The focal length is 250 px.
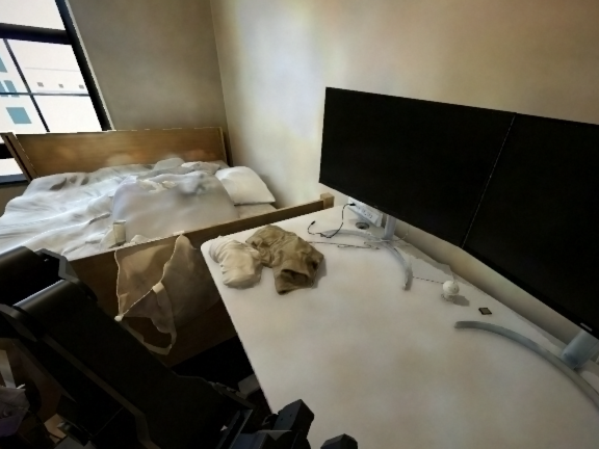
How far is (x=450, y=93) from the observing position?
2.393 ft

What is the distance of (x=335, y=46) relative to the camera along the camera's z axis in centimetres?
114.8

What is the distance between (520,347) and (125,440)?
905 mm

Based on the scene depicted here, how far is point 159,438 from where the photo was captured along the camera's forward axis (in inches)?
10.21

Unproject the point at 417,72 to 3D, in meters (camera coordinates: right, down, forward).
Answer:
(0.427, -0.536, 0.814)

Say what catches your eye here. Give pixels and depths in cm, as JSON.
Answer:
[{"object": "crumpled white cloth", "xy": [246, 271], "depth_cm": 82.4}, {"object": "crumpled brown cloth", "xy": [291, 249], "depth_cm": 83.6}, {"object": "tote bag", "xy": [157, 271], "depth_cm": 106.1}]

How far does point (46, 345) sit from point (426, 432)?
62.0 centimetres

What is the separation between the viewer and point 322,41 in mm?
1217

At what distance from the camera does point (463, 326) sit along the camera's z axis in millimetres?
639

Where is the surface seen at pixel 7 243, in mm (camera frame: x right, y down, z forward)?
(-1483, 100, 1580)

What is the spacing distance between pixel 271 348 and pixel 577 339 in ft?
2.484

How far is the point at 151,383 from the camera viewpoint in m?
0.281

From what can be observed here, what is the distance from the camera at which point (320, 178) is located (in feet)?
3.458

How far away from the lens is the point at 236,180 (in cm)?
202.3

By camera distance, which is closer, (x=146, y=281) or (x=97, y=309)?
(x=97, y=309)

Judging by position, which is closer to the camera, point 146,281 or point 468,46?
point 468,46

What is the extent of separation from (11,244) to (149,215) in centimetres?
69.2

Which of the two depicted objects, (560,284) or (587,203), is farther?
(560,284)
